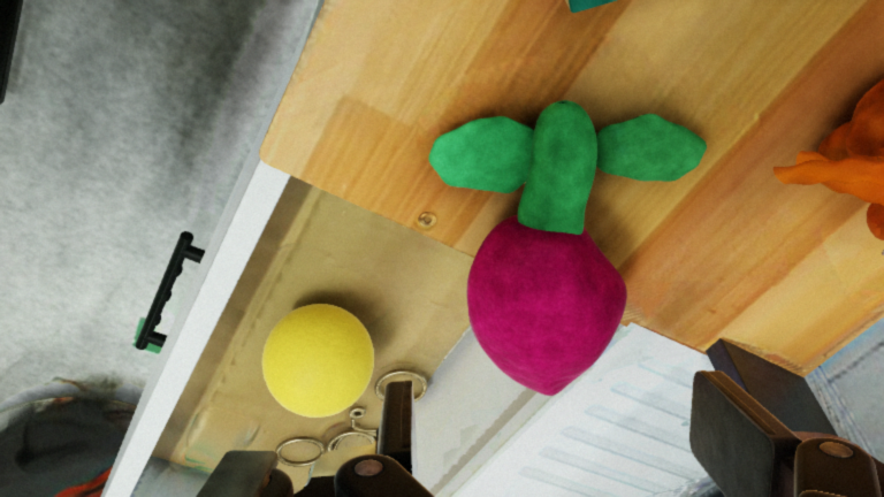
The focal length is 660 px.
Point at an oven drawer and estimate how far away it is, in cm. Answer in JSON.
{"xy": [155, 337], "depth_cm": 83.1}
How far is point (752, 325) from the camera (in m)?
0.27
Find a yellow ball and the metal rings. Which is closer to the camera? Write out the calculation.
Yellow ball: at (313, 337), depth ≈ 34.6 cm
Metal rings: at (360, 431), depth ≈ 45.9 cm
Comparison: 34.6 < 45.9
Closer to the camera: yellow ball
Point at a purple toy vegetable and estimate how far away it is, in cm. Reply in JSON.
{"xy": [518, 285], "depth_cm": 20.9}
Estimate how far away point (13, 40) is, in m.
0.74
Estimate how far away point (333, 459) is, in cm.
12.8
